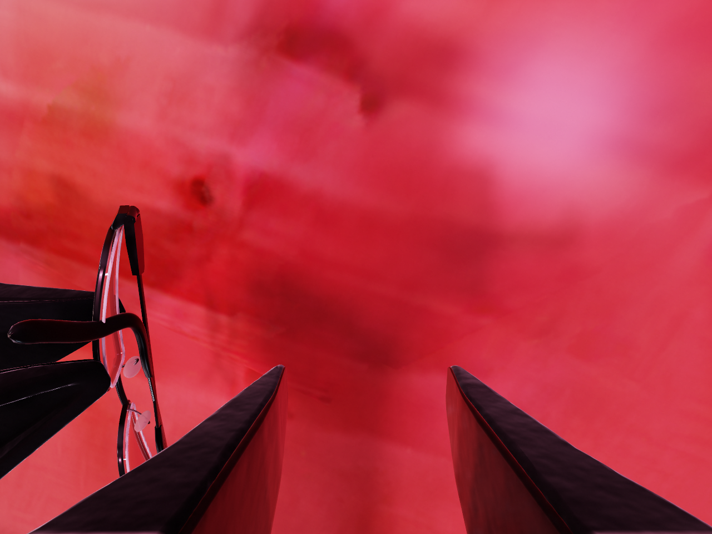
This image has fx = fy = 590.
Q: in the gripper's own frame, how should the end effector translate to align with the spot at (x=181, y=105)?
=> left 91 millimetres, then up 34 millimetres
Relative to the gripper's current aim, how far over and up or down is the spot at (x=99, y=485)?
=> left 167 millimetres, then down 202 millimetres
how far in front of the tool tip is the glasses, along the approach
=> around 35 millimetres
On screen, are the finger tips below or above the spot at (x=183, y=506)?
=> above
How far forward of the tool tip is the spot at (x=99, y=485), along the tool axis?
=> around 200 millimetres
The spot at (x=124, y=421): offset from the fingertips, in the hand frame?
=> left 77 millimetres, then down 49 millimetres, then forward 56 millimetres
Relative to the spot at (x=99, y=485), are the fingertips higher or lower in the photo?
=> higher
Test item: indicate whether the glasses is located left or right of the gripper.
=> left
